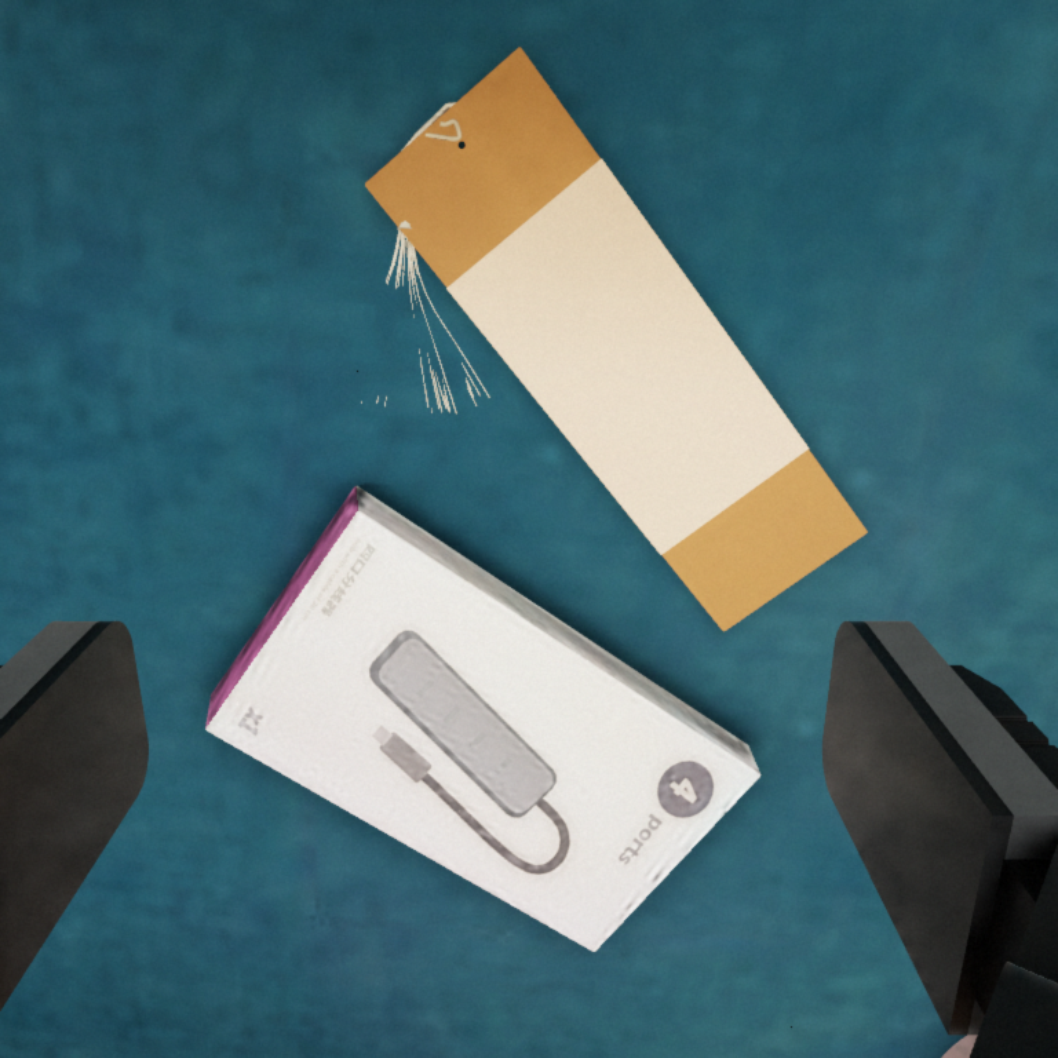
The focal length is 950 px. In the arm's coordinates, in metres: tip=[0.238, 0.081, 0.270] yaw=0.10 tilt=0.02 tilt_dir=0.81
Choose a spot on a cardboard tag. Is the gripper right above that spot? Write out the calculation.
Cardboard tag: at (606, 273)
Going straight down, the gripper lands at: (505, 355)
Gap right in the picture ≈ 0.035 m
Gap up in the picture ≈ 0.028 m
Picture right, in the arm's axes = (cos(yaw), sin(yaw)) = (cos(0.10), sin(0.10)) = (0.995, 0.100)
Picture up, in the arm's axes = (-sin(yaw), cos(yaw)) = (-0.100, 0.995)
Move = gap right × picture right + gap up × picture up = 0.035 × (0.995, 0.100) + 0.028 × (-0.100, 0.995) = (0.032, 0.031) m
Target = tip + move = (0.238, 0.081) + (0.032, 0.031) = (0.270, 0.112) m
Length of the move = √(0.032² + 0.031²) = 0.045 m
Lined up (within 0.02 m)? 0.045 ≥ 0.02, so no
